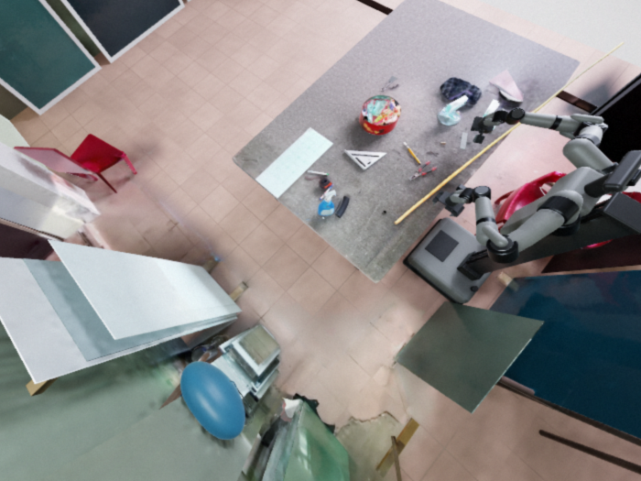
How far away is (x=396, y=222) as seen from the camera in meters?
1.62

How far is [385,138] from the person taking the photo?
1.80 meters

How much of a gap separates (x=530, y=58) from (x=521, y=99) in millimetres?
386

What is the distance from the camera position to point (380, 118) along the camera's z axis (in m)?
1.69

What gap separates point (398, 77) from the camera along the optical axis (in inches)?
76.46

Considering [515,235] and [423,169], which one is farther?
[423,169]

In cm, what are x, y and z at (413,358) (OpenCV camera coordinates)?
(57.3, 77.8, 199.5)

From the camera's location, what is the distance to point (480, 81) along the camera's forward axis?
1.95 meters

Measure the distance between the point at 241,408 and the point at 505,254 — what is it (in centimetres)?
127.6

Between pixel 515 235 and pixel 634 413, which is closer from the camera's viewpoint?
pixel 515 235

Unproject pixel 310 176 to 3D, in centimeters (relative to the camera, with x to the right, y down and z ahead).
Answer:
(-8.9, -40.6, 170.0)

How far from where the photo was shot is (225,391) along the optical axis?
1.25m

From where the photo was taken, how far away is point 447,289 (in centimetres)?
213.0

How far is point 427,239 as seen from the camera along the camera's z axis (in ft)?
7.26

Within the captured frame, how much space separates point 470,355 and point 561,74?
1.85 metres

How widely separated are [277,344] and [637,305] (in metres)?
1.89

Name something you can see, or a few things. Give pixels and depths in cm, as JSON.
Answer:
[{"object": "grey glass pane", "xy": [472, 366], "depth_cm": 165.6}, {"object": "white rectangular sheet", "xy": [273, 176], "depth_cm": 168.0}]

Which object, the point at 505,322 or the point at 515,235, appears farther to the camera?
the point at 505,322
